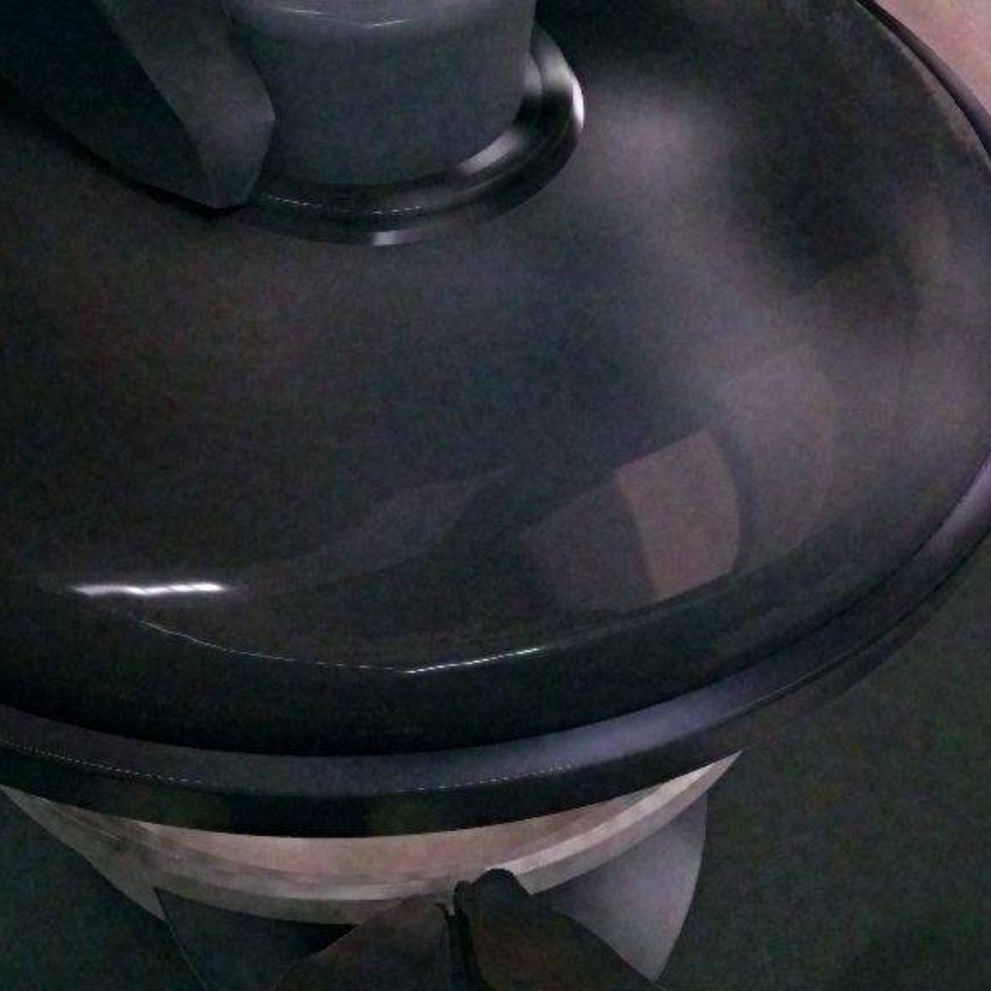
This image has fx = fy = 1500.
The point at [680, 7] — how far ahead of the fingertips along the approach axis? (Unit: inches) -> 0.7 inches
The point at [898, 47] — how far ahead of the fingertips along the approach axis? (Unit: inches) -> 0.7 inches
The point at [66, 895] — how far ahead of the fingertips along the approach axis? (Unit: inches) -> 2.0 inches
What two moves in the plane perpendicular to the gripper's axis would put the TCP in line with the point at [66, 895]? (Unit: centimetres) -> 5.3 centimetres to the left, then 3.8 centimetres down
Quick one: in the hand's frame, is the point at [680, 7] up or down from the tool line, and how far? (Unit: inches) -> 3.3 inches up
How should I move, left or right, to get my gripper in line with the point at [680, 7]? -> Right
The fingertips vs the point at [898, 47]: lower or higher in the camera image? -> Lower
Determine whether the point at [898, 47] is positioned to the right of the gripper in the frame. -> Yes
